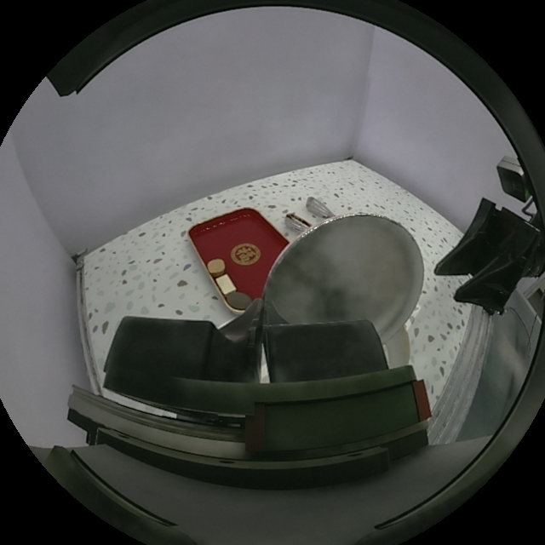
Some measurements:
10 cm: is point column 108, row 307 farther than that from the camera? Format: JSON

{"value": true}

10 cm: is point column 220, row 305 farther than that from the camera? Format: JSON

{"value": true}

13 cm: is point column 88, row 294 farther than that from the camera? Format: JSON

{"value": true}

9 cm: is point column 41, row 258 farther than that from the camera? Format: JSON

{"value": true}

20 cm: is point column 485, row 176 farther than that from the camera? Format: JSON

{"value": true}

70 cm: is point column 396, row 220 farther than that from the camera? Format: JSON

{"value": false}

